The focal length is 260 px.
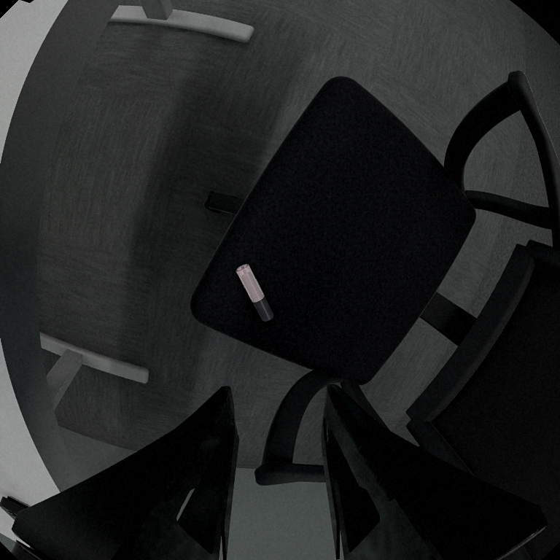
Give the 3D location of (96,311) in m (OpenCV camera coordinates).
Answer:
(-0.680, 0.118, 0.812)

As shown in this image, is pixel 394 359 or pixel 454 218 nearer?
pixel 454 218

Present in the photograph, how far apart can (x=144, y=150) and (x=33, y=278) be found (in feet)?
2.64

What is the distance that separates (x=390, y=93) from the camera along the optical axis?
75.3cm

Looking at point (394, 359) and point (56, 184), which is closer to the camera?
point (56, 184)

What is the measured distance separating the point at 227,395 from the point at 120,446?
1.56 meters

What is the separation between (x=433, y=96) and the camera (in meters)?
0.78

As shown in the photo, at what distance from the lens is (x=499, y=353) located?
0.34 metres

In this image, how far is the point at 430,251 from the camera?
1.398 ft

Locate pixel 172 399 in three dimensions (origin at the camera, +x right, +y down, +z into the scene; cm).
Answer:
(-46.8, 52.2, 100.3)

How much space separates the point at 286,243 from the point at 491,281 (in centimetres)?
145.7

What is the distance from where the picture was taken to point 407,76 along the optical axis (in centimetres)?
73.4

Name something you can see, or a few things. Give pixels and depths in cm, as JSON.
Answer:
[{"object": "cosmetic tube", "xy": [253, 284], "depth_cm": 36.1}]

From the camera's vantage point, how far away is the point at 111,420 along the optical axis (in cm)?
98.7

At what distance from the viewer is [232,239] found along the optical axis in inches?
14.26

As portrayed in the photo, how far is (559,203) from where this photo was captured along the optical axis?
21.6 cm

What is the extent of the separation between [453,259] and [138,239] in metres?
0.87

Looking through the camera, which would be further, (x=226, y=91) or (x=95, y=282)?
(x=95, y=282)
